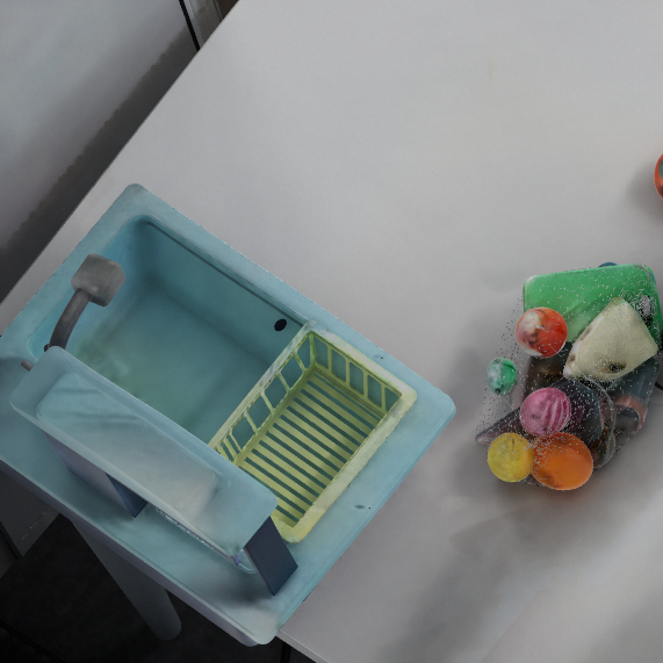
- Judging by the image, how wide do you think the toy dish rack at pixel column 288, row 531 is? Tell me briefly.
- 0.13 metres or so.
